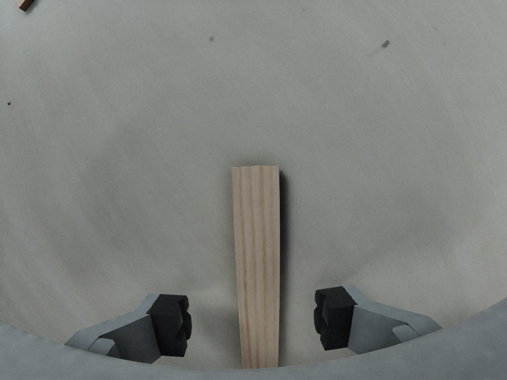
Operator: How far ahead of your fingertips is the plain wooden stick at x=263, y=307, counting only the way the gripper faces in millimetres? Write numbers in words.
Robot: Ten millimetres
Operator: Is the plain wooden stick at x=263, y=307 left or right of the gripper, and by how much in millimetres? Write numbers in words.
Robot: Right five millimetres
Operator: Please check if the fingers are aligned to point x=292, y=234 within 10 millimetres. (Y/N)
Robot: N
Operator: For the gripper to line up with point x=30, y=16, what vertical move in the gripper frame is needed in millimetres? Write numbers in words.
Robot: Up one hundred fifty-six millimetres
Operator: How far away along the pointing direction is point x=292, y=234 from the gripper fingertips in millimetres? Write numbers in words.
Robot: Seventeen millimetres
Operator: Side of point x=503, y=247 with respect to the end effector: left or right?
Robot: Right
